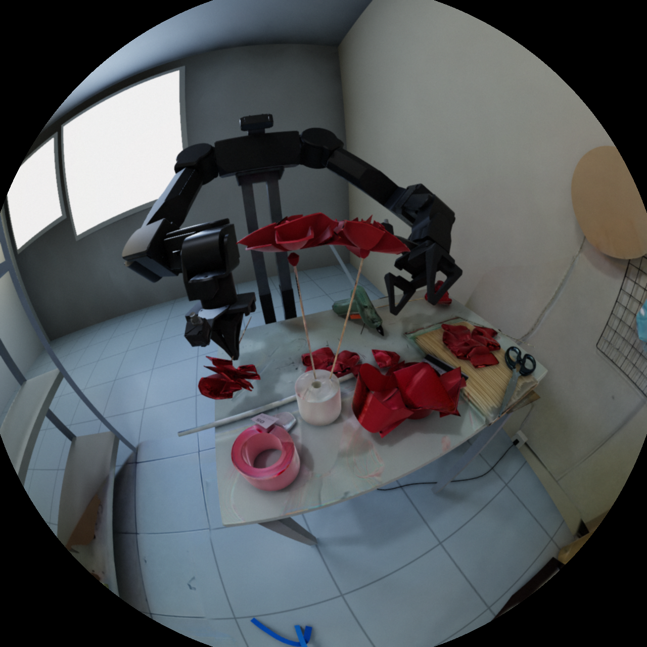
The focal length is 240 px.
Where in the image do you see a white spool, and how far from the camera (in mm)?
(313, 401), 275 mm

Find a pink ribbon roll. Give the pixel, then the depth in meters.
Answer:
(270, 434), 0.251 meters

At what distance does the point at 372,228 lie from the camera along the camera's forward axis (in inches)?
8.13

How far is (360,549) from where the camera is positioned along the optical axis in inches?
22.12

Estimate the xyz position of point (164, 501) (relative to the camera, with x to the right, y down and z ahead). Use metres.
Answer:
(-0.721, 0.806, 0.677)

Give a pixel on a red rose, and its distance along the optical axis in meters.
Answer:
[225, 375], 0.277 meters

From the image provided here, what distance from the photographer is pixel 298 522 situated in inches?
26.36

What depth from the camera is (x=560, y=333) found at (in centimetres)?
56.1

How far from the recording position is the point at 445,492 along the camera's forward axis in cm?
70.2

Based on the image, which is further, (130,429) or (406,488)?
(130,429)

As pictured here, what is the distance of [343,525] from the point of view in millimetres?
654

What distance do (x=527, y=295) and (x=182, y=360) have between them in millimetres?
2087

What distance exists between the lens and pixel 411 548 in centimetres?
53.4

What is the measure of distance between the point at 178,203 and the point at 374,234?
545 millimetres

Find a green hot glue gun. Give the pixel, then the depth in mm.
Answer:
(362, 299), 441 mm

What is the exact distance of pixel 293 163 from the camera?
2.013ft

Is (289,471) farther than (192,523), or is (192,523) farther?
(192,523)

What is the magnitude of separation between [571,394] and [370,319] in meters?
0.90

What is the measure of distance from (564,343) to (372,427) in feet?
2.94

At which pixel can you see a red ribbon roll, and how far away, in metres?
(410, 390), 0.249 metres

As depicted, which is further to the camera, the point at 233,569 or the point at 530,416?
the point at 530,416

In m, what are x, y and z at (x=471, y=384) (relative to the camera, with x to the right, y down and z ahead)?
(0.232, 0.096, 0.310)
